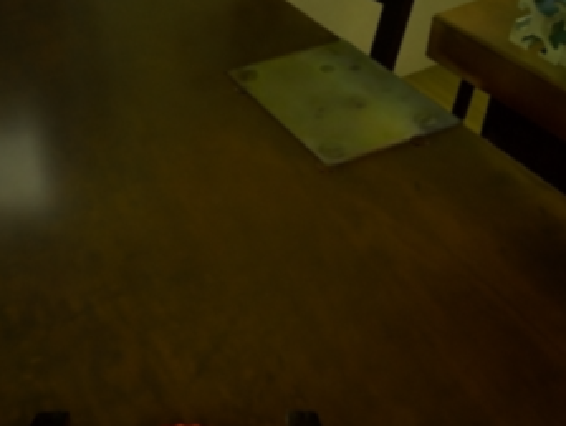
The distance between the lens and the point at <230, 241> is 23.7 centimetres.
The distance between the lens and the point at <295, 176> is 26.5 centimetres.
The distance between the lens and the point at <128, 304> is 21.3 centimetres.
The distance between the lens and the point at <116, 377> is 19.3 centimetres.
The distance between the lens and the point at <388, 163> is 27.5 centimetres.
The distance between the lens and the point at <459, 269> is 23.5 centimetres.
